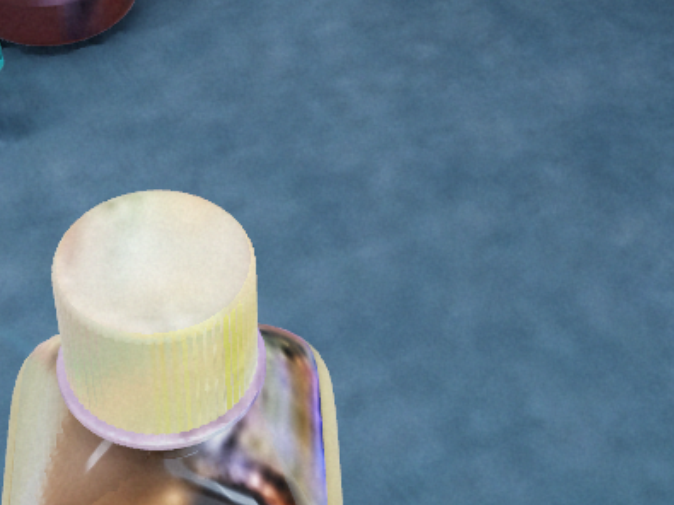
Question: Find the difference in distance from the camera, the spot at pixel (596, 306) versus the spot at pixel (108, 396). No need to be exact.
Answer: Depth difference is 27 cm.

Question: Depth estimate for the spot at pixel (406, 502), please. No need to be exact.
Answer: Around 48 cm.

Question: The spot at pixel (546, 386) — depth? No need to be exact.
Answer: The depth is 51 cm.

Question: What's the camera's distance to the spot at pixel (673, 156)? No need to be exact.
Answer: 58 cm.

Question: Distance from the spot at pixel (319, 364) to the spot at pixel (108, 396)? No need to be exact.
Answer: roughly 6 cm

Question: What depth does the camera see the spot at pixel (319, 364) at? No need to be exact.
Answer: 31 cm, roughly.

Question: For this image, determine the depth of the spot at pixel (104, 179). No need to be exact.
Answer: Around 57 cm.

